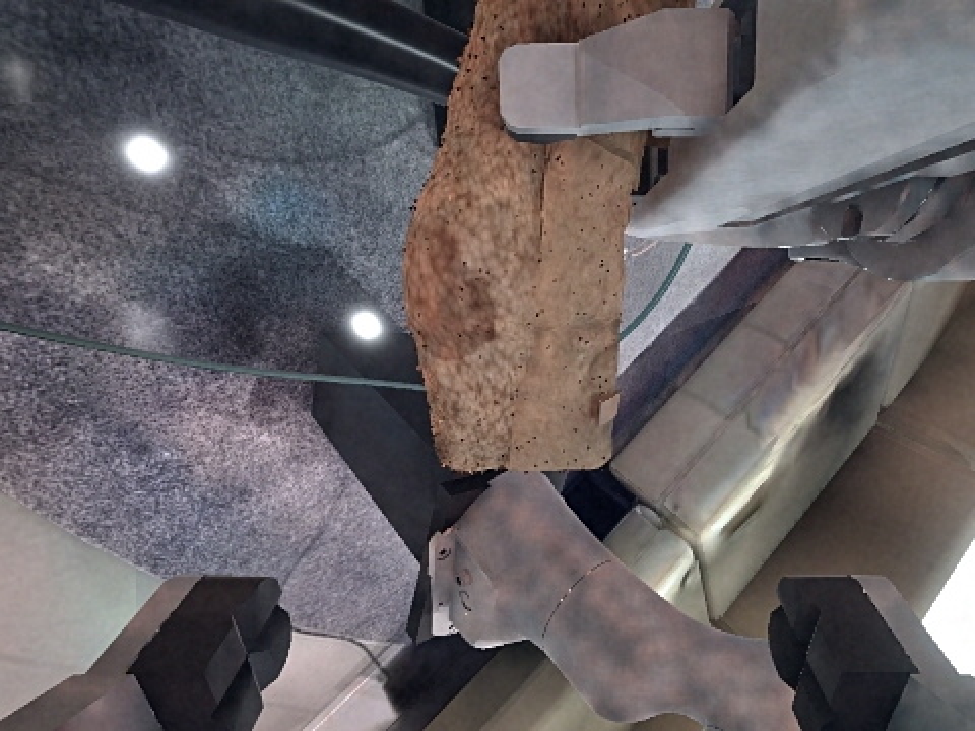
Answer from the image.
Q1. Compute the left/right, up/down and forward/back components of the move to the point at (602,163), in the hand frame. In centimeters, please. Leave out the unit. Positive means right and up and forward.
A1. (+1.7, +6.0, +8.5)

